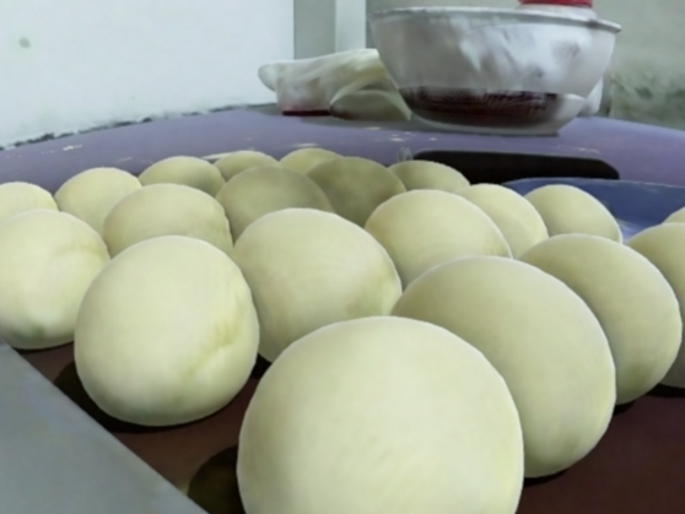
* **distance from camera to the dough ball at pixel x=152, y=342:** 0.091 m
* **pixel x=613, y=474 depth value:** 0.086 m
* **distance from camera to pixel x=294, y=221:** 0.114 m
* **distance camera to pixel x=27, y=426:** 0.087 m
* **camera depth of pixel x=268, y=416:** 0.065 m
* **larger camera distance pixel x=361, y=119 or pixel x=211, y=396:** pixel x=361, y=119
